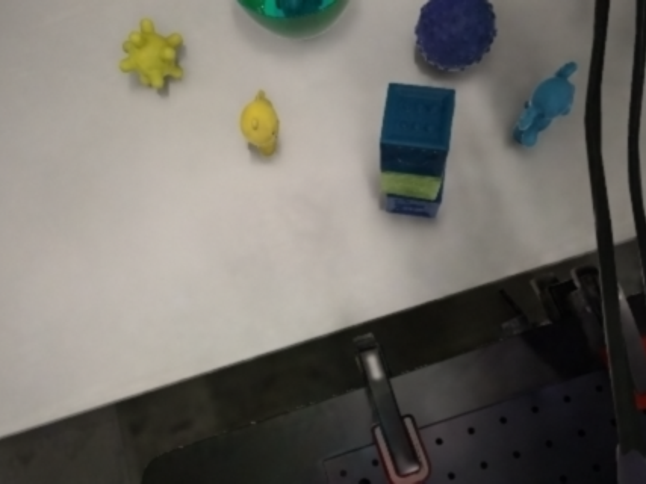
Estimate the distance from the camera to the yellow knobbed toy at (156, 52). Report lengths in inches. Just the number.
23.4
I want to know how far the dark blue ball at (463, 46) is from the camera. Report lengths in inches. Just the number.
21.6
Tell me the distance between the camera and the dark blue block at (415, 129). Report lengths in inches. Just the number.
16.9
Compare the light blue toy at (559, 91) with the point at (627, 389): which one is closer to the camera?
point at (627, 389)
